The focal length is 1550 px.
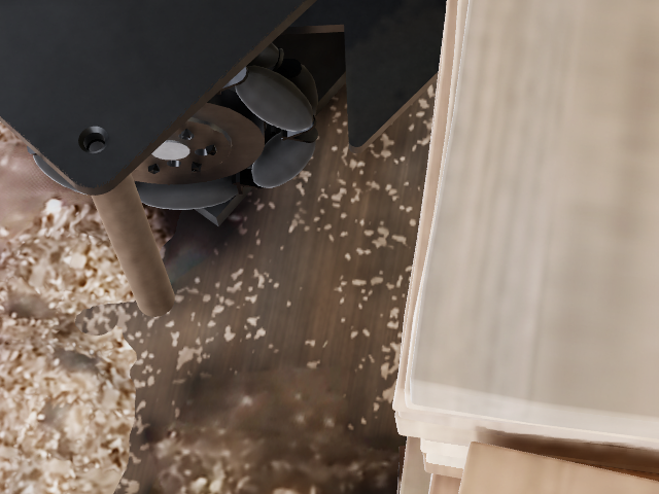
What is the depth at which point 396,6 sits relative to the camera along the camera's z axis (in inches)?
34.65

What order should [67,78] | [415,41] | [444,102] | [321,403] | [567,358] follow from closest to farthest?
[567,358], [444,102], [67,78], [415,41], [321,403]

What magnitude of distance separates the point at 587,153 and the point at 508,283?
31 millimetres

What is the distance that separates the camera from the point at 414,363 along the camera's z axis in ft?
0.92

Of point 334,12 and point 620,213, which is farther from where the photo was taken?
point 334,12

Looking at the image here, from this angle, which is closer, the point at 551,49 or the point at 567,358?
the point at 567,358

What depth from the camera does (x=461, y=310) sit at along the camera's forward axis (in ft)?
0.94

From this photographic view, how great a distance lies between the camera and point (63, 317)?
96.5 centimetres

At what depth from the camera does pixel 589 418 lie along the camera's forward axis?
0.28 meters

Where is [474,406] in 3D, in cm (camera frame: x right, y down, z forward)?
(2.7, 2.9, 28.5)

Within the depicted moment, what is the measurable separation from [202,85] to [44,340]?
0.35 m

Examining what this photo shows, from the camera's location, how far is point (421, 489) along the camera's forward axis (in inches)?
16.54

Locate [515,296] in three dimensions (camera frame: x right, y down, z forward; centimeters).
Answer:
(3.4, 0.9, 28.6)

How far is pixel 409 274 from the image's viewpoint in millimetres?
970

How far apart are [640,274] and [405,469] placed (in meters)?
0.15

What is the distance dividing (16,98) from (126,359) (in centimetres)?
32.6

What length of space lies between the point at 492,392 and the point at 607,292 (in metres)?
0.03

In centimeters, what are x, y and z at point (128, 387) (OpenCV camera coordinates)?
(-12.3, 8.6, 94.6)

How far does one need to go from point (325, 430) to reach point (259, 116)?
0.20 meters

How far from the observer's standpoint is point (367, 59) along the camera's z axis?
86.7 cm

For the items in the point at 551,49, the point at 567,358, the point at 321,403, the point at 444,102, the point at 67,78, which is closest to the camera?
the point at 567,358

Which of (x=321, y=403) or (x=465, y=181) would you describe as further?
(x=321, y=403)

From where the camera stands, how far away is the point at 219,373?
0.95 metres
